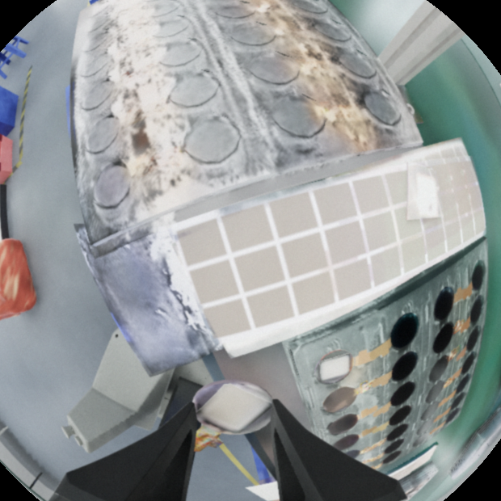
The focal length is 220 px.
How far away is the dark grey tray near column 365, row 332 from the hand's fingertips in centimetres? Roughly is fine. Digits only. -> 15
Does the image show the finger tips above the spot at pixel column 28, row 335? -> no
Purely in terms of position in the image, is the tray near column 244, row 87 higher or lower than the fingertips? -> higher
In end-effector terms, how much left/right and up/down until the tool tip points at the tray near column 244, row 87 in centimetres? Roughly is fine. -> 1 to the right / 20 up
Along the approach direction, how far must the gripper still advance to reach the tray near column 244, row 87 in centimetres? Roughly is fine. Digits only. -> 7
